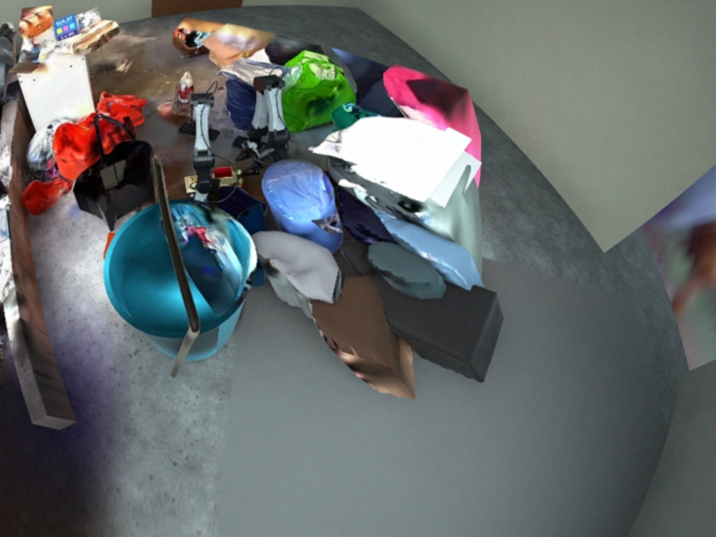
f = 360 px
### how far is it the white sheet @ [394, 163] to the black bag @ [135, 175]
No need to be exact.
3 ft

### how far is it the white bag @ [296, 264] to the pink cloth @ [419, 97]
No need to be exact.
3 ft

### how far is it the point at [147, 199] to the point at [373, 179]
No need to be exact.
3 ft

### how far is it the point at [118, 198] to the point at [307, 203]
No need to be exact.
3 ft

### camera to the white bag @ [296, 264] distance pls
No need to be exact.
4 ft

### What's the as-the-crow-flies distance from the point at [201, 149] to the point at [90, 130]? No need to be exact.
2 ft

### Camera-to-white sheet @ [394, 163] range? No need to be exact.
4 ft

